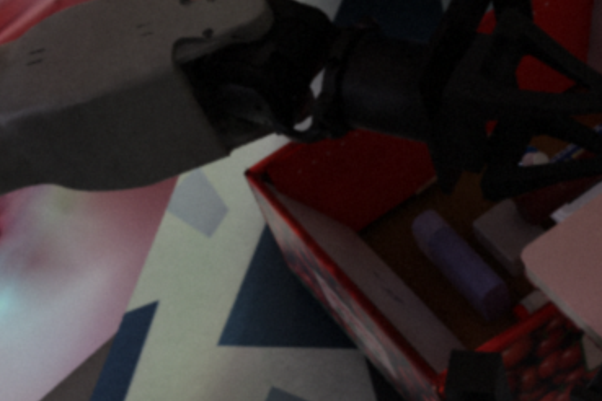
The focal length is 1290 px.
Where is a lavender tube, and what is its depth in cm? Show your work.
Position in the image: (483, 294)
Edges: (416, 217), (505, 311)
Apparent size = √((505 − 416)² + (311 − 217)²) = 129 px
Real size ≈ 9.0 cm
Depth = focal length × real size ÷ apparent size = 1290 × 9.0 ÷ 129 = 90.0 cm
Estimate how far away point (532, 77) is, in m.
0.930
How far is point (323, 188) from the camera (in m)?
0.881
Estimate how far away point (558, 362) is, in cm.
76.4
